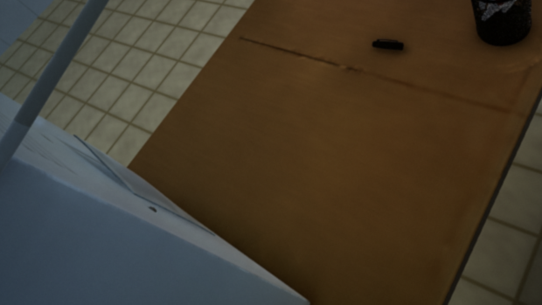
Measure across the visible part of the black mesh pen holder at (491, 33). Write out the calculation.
True span ≈ 8.4 cm
Edge pixels: (472, 4), (531, 8)
Span in the image = √((531 - 472)² + (8 - 4)²) = 59 px
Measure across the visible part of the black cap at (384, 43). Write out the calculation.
True span ≈ 5.3 cm
Edge pixels: (372, 43), (403, 45)
Span in the image = √((403 - 372)² + (45 - 43)²) = 31 px
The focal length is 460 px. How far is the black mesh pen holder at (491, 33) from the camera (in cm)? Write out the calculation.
Depth = focal length × true span / span in the image = 460 × 8.4 / 59 = 65.5 cm
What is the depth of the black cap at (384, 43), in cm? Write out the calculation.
Depth = focal length × true span / span in the image = 460 × 5.3 / 31 = 78.6 cm
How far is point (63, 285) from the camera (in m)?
0.284
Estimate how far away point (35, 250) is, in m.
0.263
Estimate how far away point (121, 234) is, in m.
0.306
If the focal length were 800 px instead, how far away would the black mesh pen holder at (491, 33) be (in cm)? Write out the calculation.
Depth = focal length × true span / span in the image = 800 × 8.4 / 59 = 113.9 cm
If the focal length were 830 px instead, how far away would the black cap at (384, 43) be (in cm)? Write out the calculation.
Depth = focal length × true span / span in the image = 830 × 5.3 / 31 = 141.9 cm
